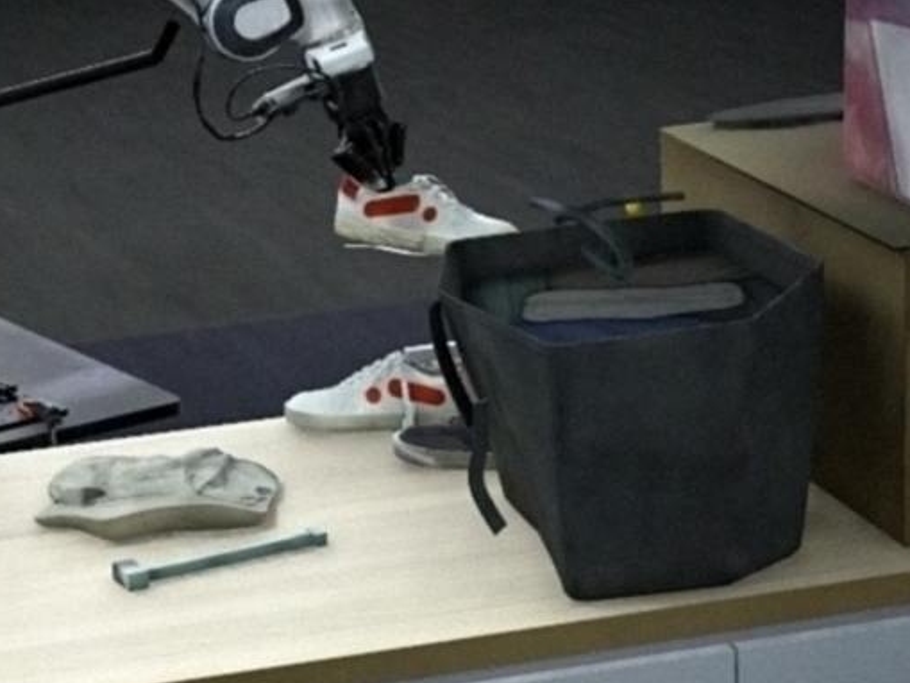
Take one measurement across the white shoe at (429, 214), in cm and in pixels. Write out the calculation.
Physical size ~ 18.9 cm
Edge pixels: (336, 213), (486, 216)
Apparent size = sqrt((486 - 336)**2 + (216 - 213)**2) = 150 px
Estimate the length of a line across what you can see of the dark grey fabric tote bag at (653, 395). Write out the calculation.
Physical size ~ 38.0 cm
Edge pixels: (454, 400), (818, 391)
Apparent size = sqrt((818 - 454)**2 + (400 - 391)**2) = 364 px
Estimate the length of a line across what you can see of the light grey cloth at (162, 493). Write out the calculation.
Physical size ~ 25.8 cm
Edge pixels: (53, 502), (278, 484)
Apparent size = sqrt((278 - 53)**2 + (502 - 484)**2) = 226 px
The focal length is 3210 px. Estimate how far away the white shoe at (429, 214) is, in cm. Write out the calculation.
Depth = focal length * physical size / apparent size = 3210 * 18.9 / 150 = 404.5 cm
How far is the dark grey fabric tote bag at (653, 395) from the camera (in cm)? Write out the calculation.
Depth = focal length * physical size / apparent size = 3210 * 38.0 / 364 = 335.1 cm
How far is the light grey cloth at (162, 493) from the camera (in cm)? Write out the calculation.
Depth = focal length * physical size / apparent size = 3210 * 25.8 / 226 = 366.5 cm
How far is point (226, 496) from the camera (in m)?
3.627
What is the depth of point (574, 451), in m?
3.223
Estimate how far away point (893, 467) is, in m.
3.384
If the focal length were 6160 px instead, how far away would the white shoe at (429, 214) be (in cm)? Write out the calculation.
Depth = focal length * physical size / apparent size = 6160 * 18.9 / 150 = 776.2 cm
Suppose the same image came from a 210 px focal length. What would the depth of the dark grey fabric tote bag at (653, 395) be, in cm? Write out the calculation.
Depth = focal length * physical size / apparent size = 210 * 38.0 / 364 = 21.9 cm
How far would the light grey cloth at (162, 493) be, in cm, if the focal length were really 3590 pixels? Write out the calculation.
Depth = focal length * physical size / apparent size = 3590 * 25.8 / 226 = 409.8 cm
